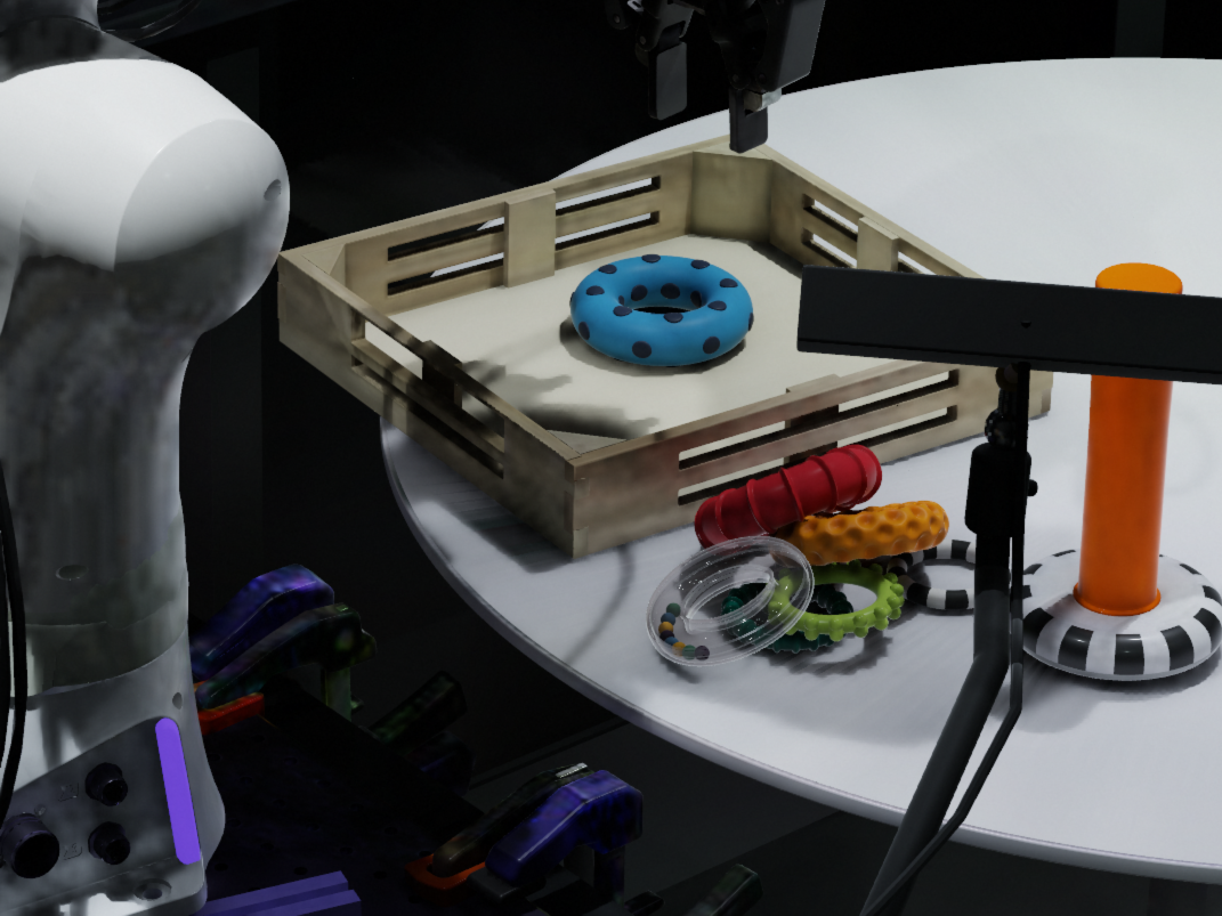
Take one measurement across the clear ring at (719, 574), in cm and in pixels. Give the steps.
True size ≈ 8.3 cm
Opposite edges: (651, 640), (807, 562)
Size in the image = √((807 - 651)² + (640 - 562)²) = 174 px
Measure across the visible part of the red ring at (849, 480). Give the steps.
True size ≈ 9.5 cm
Opposite edges: (695, 526), (880, 466)
Size in the image = √((880 - 695)² + (526 - 466)²) = 194 px
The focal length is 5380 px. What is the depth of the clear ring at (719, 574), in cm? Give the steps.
Distance = focal length × true size / size in the image = 5380 × 8.3 / 174 = 256.6 cm
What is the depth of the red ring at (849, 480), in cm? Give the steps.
Distance = focal length × true size / size in the image = 5380 × 9.5 / 194 = 263.5 cm
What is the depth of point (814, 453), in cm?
272.1
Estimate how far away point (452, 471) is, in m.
2.72
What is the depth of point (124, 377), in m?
2.19
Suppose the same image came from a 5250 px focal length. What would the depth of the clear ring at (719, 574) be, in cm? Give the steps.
Distance = focal length × true size / size in the image = 5250 × 8.3 / 174 = 250.4 cm
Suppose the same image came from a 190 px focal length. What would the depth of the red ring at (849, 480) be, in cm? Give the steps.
Distance = focal length × true size / size in the image = 190 × 9.5 / 194 = 9.3 cm
